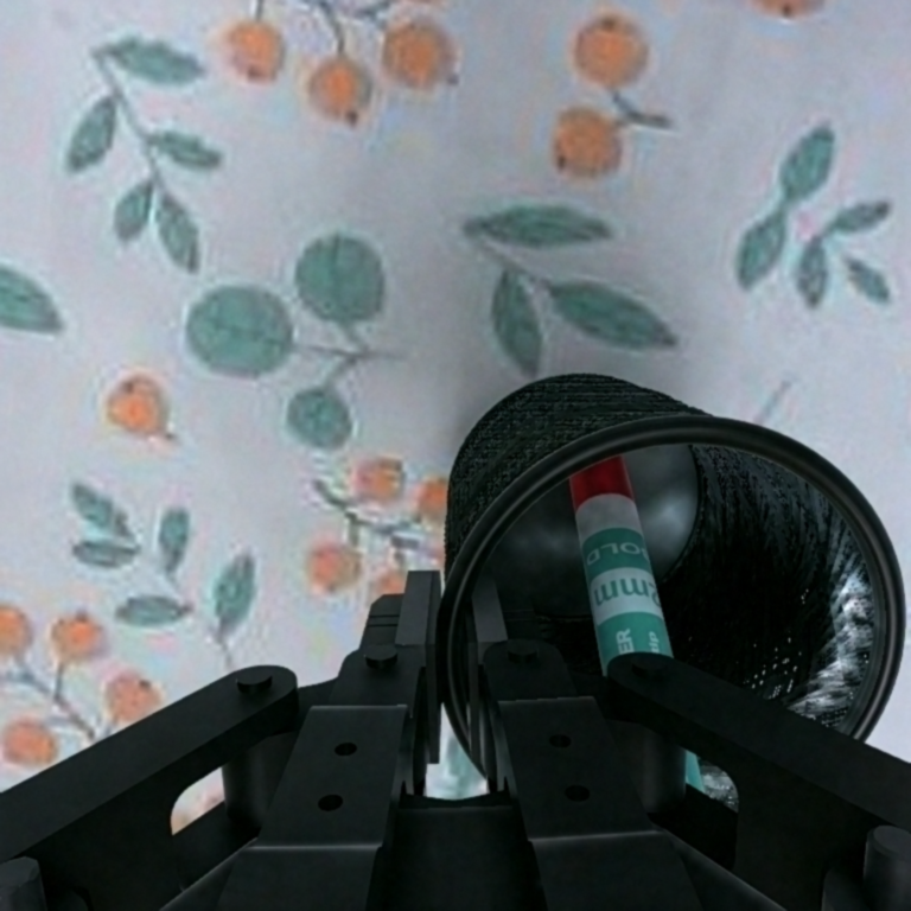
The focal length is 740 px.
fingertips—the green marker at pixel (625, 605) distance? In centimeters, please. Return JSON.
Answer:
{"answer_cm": 4.3}
